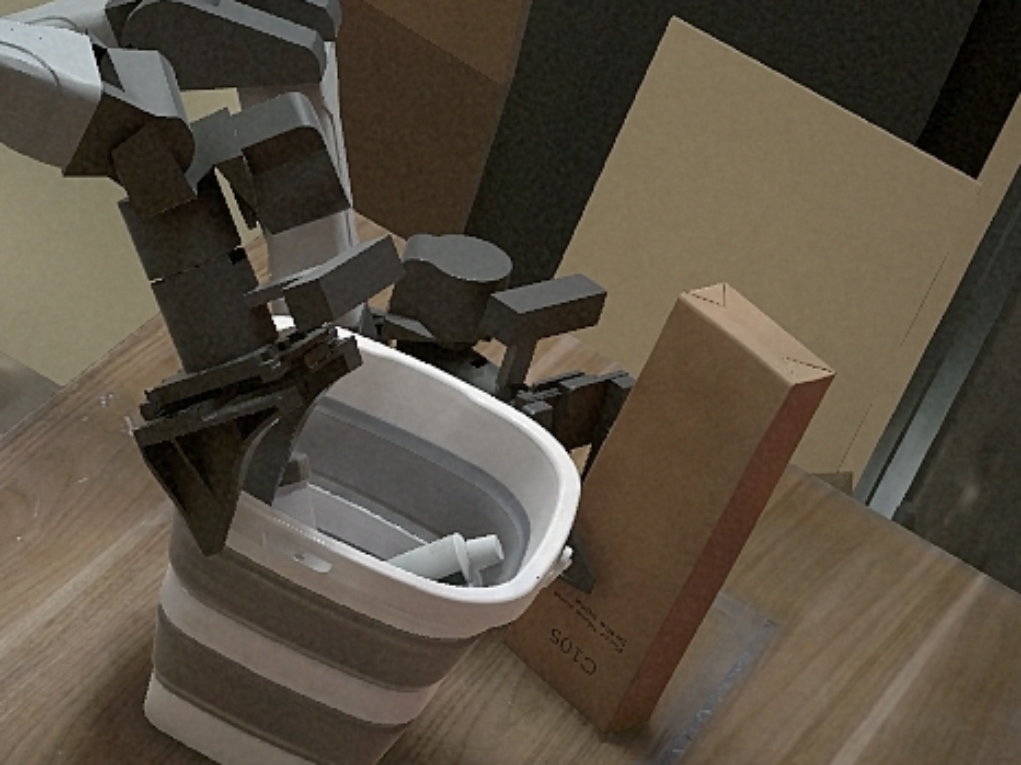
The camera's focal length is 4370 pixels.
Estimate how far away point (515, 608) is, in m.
2.497
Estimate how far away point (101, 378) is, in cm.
291.2
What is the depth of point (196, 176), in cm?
239.5
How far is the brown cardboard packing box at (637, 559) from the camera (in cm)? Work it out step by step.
Real span ≈ 28.8 cm
Edge pixels: (563, 699), (767, 315)
Apparent span = √((767 − 563)² + (699 − 315)²) = 435 px
Distance from the camera = focal length × real span ÷ apparent span = 4370 × 28.8 ÷ 435 = 289.3 cm
